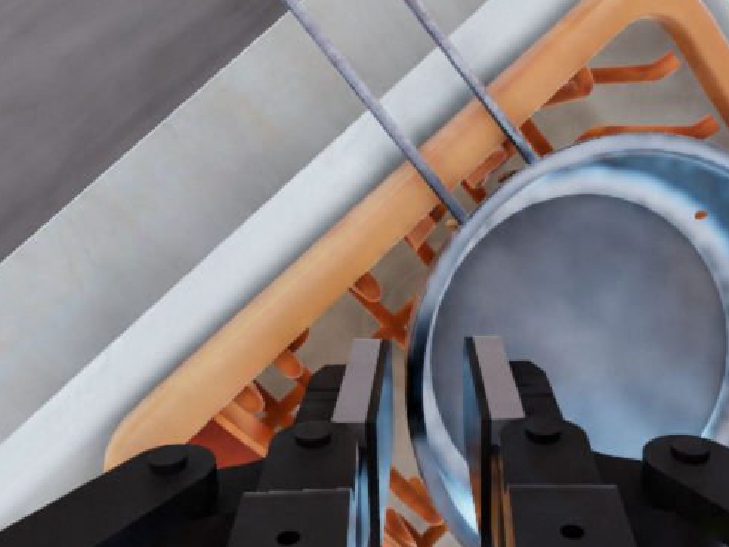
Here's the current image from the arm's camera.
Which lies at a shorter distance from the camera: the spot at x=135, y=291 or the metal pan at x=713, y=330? the metal pan at x=713, y=330
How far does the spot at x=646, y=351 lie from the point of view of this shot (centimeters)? 20.0 cm
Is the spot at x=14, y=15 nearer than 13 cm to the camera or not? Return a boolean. false
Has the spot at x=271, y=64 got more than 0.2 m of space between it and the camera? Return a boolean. true
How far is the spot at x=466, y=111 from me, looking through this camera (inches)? 6.5 in
